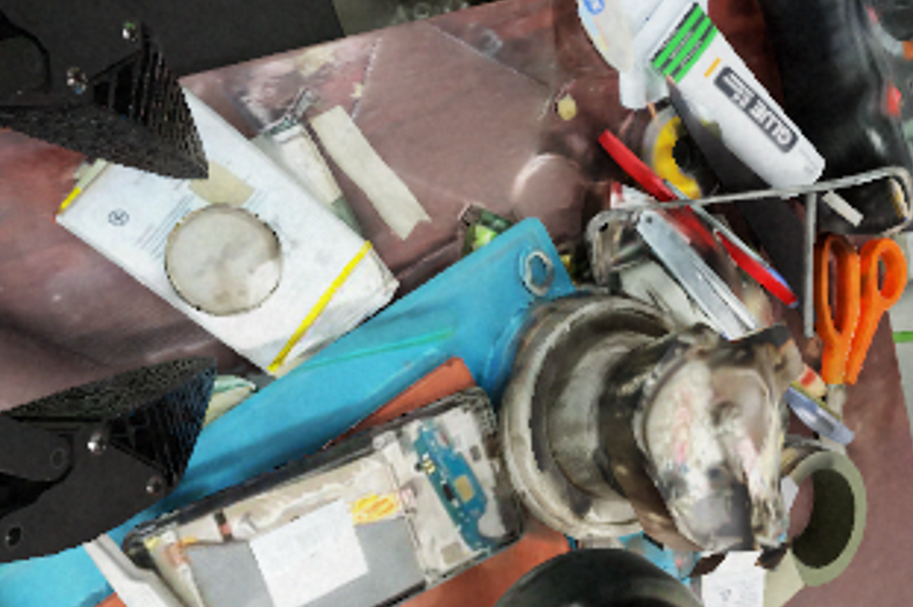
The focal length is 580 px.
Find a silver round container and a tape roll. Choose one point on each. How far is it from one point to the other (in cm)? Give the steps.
Silver round container: pixel (221, 247), depth ≈ 20.4 cm
Tape roll: pixel (829, 552), depth ≈ 34.8 cm
Difference across the image ≈ 35.0 cm
Depth difference = 34.8 − 20.4 = 14.4 cm
Total distance = √(difference across the image² + depth difference²) = √(35.0² + 14.4²) = 37.8 cm
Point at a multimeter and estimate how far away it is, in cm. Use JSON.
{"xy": [832, 36], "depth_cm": 29.2}
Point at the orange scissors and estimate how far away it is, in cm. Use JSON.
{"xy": [844, 332], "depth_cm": 35.1}
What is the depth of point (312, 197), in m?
0.235
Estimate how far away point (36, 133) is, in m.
0.134
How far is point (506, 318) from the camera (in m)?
0.260
